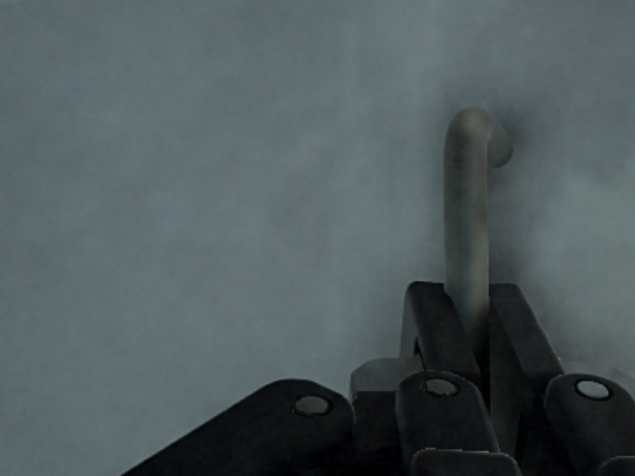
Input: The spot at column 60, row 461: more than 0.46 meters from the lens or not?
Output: nope
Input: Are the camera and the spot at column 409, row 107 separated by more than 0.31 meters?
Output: nope
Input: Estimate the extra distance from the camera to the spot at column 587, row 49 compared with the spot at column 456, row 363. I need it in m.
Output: 0.054 meters
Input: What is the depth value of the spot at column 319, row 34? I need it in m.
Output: 0.218 meters
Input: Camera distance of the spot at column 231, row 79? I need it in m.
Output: 0.225 meters
